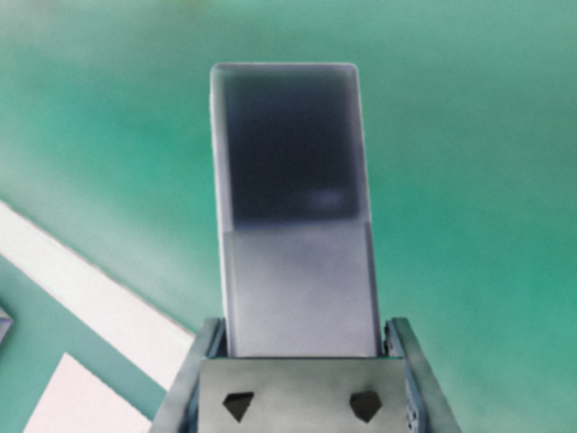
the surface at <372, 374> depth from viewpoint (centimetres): 6.0
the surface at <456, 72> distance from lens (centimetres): 32.0
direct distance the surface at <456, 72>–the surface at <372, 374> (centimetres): 30.6
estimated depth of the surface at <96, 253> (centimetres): 42.3
